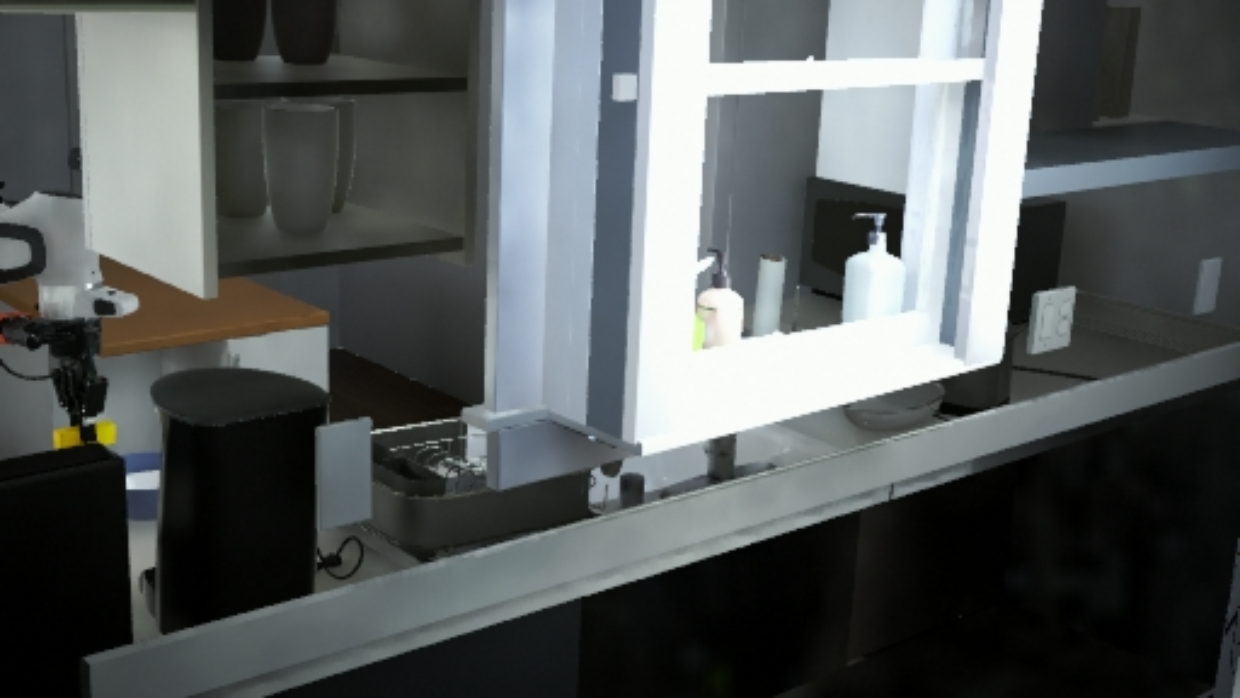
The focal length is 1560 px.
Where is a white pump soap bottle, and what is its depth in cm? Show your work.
Position in the image: (880, 287)
Opposite edges: (845, 269), (905, 269)
Size in pixels = 905 - 845 = 60 px
Actual size ~ 9.6 cm
Distance = focal length * actual size / size in pixels = 1560 * 9.6 / 60 = 249.6 cm
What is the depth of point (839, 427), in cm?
294.5
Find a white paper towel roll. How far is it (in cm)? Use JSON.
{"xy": [768, 287], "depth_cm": 301.6}
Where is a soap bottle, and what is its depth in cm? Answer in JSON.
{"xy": [720, 316], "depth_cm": 226.3}
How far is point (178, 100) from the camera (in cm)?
173.1
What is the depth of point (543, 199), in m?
2.03
